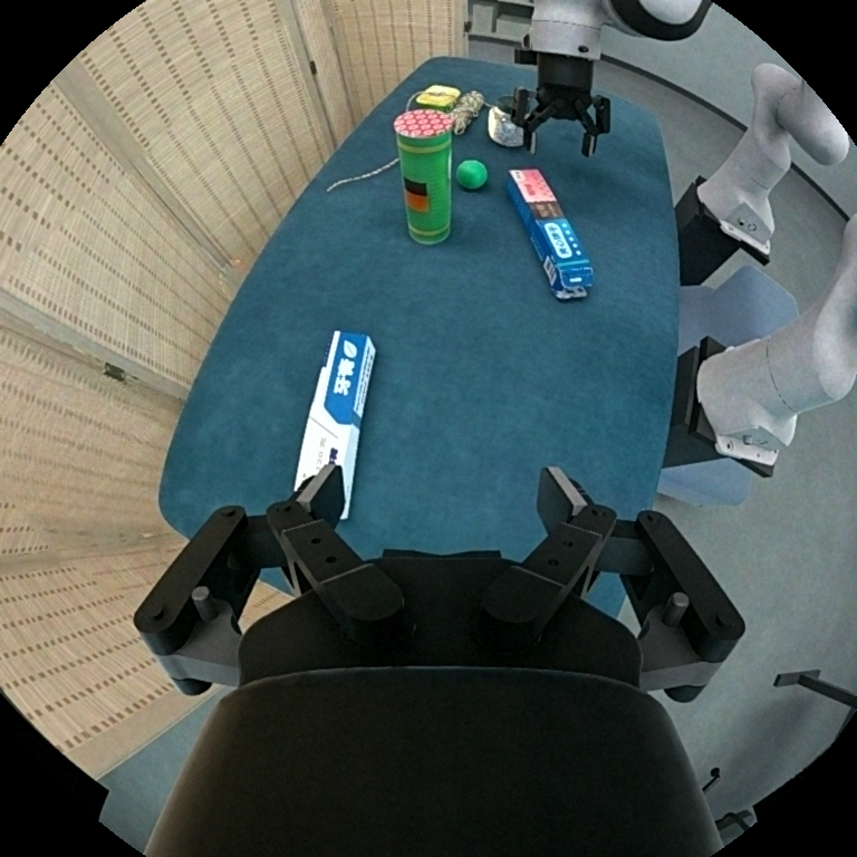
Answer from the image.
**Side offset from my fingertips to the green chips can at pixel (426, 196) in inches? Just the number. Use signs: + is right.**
-0.7

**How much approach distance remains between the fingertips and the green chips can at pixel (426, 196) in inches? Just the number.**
12.6

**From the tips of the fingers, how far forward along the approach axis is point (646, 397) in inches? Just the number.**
11.9

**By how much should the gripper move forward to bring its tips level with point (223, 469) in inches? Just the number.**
10.1

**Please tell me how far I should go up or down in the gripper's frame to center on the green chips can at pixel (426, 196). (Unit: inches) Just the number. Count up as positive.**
+9.7

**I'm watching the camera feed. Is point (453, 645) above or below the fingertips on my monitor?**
below

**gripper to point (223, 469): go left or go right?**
left

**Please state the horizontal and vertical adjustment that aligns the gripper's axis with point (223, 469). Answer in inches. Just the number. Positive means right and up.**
(-12.0, -4.5)

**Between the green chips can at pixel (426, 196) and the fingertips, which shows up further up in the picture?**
the green chips can at pixel (426, 196)

